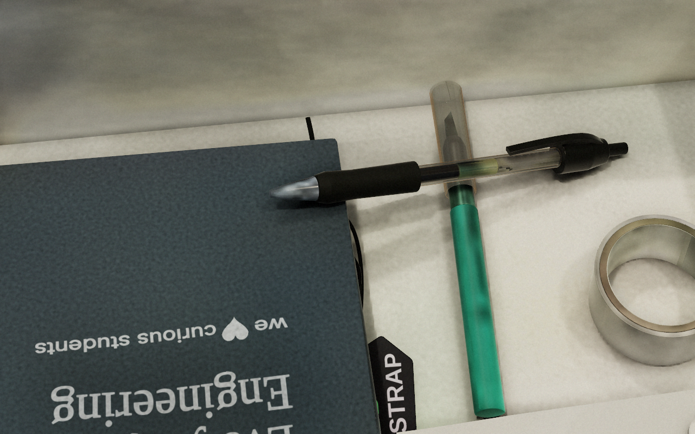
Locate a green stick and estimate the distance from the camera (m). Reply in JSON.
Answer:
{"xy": [479, 314], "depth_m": 0.419}

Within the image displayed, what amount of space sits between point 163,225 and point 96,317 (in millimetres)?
41

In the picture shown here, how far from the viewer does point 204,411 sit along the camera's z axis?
38.1cm

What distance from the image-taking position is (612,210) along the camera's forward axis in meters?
0.454

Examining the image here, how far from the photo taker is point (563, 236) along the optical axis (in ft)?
1.470

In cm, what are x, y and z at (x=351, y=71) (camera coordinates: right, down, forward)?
(0.1, -5.5, 46.1)

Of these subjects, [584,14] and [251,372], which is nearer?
[251,372]

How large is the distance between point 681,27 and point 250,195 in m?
0.176

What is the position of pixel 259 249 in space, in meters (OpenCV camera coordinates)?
(-0.030, 0.011, 0.414)

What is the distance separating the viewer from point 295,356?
392mm

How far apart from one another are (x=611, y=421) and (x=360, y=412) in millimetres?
78

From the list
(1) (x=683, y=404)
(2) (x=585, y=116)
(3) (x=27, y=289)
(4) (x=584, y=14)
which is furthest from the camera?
(2) (x=585, y=116)

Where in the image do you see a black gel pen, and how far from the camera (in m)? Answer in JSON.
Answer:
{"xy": [400, 180], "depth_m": 0.426}

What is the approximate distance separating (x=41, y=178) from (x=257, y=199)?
0.077 m

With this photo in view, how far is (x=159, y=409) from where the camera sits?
0.381 m

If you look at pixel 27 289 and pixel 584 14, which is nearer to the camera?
pixel 27 289

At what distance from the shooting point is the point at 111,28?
1.403 ft

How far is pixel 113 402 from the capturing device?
38.2 centimetres

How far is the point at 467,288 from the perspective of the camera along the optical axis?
425 mm

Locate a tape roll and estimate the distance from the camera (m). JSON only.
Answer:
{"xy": [631, 240], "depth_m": 0.428}
